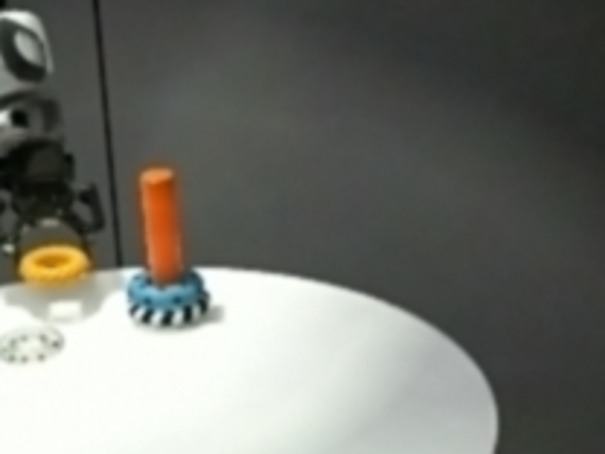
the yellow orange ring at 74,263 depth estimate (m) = 2.84
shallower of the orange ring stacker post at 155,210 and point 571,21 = orange ring stacker post at 155,210
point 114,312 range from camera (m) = 2.86
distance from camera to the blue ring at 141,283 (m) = 2.81
